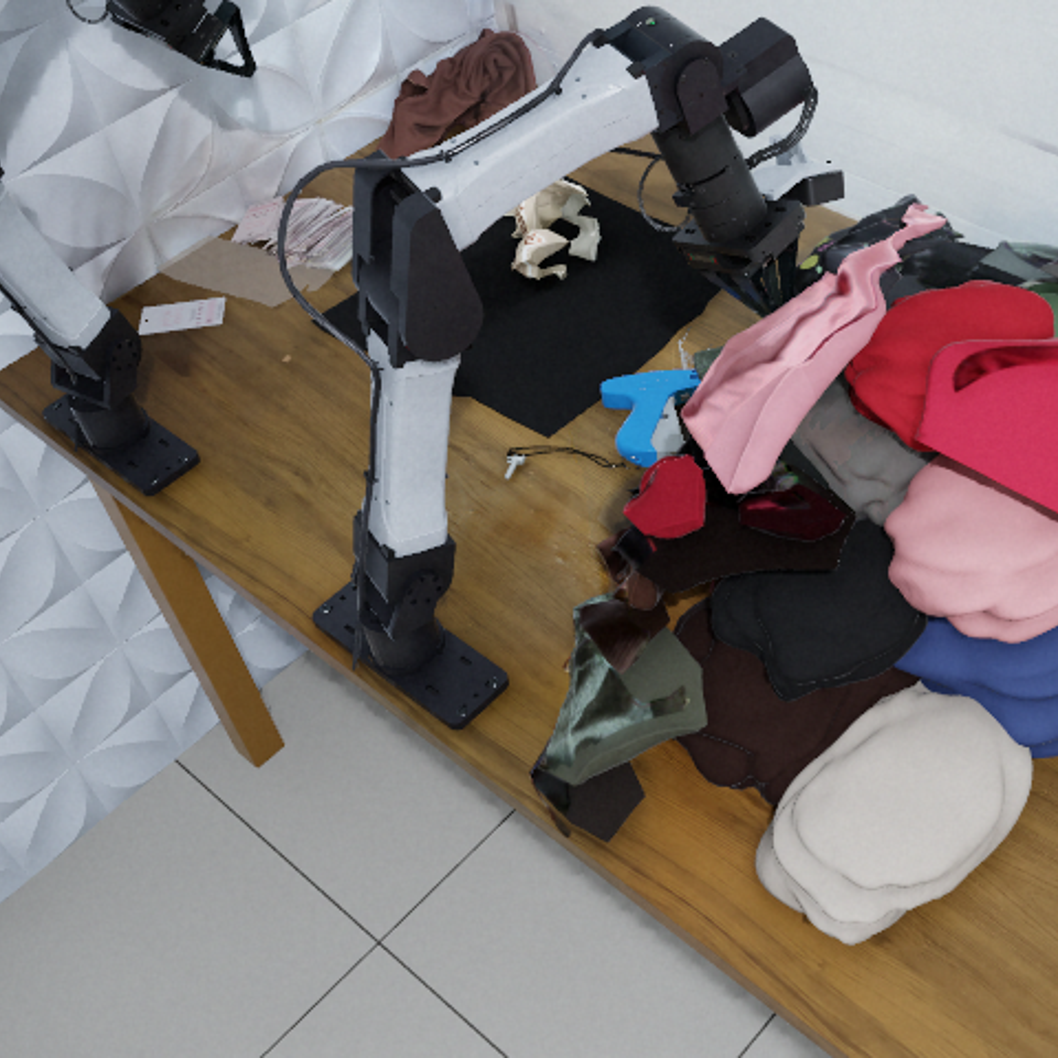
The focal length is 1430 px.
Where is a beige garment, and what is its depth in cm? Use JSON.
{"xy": [970, 785], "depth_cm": 109.6}
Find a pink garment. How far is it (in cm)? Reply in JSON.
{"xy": [739, 391], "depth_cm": 115.7}
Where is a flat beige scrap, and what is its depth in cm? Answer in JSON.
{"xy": [208, 254], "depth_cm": 173.0}
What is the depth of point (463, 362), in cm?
155.7
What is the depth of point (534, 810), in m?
1.183
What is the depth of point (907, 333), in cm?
119.7
